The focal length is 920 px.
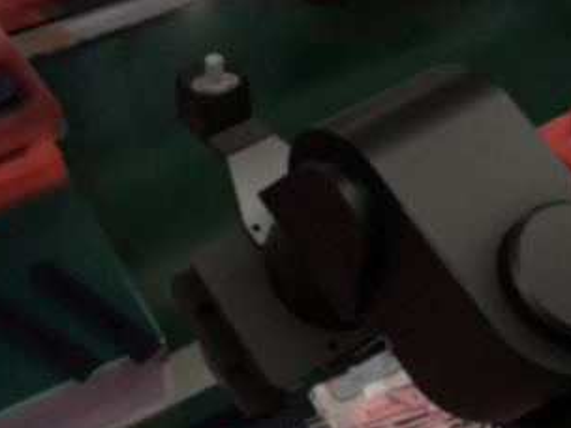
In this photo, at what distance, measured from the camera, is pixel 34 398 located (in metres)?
0.580

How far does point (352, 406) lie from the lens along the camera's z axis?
66.0 cm

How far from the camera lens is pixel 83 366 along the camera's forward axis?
1.936 ft

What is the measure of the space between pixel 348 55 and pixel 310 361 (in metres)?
0.681

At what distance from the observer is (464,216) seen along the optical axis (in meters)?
0.277

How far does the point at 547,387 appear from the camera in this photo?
0.274 metres

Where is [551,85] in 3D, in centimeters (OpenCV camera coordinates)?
(26.8, -13.0, 97.0)

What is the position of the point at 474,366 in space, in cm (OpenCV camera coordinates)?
(5.6, 4.6, 28.1)

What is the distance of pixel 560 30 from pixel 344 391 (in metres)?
0.554

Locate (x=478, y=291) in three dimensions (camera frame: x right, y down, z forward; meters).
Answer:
(0.054, 0.022, 0.267)

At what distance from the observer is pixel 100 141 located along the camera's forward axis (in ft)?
2.918

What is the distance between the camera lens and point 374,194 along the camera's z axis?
28.2 cm

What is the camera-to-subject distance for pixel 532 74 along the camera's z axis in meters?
0.983

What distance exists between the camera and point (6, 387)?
1.905ft
